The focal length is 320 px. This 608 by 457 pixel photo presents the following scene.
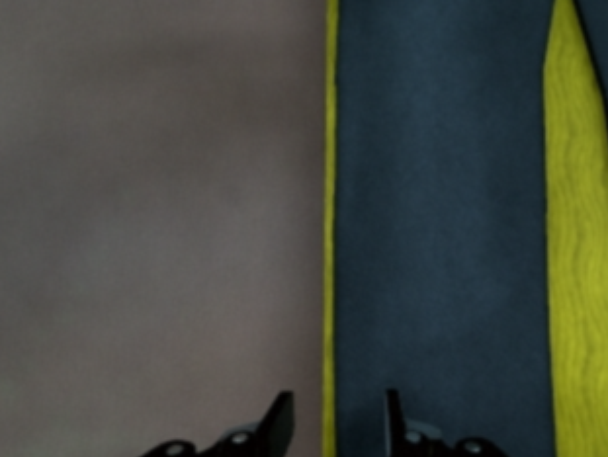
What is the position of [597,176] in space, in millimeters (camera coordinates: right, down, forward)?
(176, -31, 165)

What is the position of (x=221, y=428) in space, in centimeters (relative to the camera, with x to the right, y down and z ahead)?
(-5.9, 15.8, 24.8)

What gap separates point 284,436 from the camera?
0.13m

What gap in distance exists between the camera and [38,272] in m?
0.32

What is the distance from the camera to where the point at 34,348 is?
297 millimetres

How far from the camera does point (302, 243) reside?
0.28 meters

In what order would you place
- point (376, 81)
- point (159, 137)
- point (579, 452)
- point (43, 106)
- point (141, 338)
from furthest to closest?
point (43, 106)
point (159, 137)
point (141, 338)
point (376, 81)
point (579, 452)

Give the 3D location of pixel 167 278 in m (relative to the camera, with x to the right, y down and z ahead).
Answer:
(-0.105, 0.047, 0.293)

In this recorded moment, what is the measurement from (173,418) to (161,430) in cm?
1.2

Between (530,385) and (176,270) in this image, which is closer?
(530,385)

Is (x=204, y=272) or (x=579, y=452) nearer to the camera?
(x=579, y=452)

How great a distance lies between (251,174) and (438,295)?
0.660 ft

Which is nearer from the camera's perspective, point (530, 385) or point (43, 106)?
point (530, 385)

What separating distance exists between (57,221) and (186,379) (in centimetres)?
17.5

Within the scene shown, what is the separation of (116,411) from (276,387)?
12.5cm

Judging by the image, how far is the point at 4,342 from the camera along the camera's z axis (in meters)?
0.30

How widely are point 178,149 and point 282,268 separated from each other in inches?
5.59

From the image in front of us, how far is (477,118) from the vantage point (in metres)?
0.19

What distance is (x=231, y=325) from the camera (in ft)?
0.89

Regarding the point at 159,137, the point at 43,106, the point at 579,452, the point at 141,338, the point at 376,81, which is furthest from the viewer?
the point at 43,106

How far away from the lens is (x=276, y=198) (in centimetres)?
29.6

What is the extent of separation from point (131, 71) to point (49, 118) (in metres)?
0.08

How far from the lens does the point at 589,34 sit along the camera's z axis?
188 mm
